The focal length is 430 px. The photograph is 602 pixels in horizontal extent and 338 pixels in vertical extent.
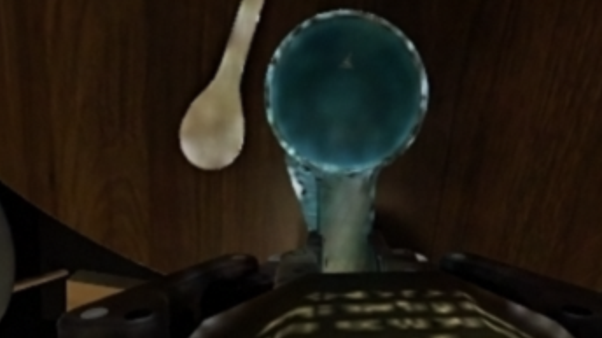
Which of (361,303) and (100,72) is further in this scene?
(100,72)

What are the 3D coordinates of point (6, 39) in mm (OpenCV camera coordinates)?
(-171, -75, 270)

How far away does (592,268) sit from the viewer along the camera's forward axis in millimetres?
282

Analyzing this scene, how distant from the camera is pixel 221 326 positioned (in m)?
0.052

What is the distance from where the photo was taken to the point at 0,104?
0.923 ft

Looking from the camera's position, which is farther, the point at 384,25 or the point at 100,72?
the point at 100,72

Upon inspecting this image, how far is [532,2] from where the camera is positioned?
0.793ft

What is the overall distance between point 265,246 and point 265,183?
45 millimetres

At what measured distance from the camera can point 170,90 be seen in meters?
0.271

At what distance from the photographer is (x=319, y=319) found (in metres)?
0.041

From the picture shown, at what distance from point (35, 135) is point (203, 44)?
4.85 inches

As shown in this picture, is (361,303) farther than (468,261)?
No

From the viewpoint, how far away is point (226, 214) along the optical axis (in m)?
0.290

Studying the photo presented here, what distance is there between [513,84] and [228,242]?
0.680 ft

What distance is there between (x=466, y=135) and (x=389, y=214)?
7.0 centimetres

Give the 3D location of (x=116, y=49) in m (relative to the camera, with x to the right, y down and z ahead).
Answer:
(-0.107, -0.069, 0.267)

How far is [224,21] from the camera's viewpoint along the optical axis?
0.846 feet
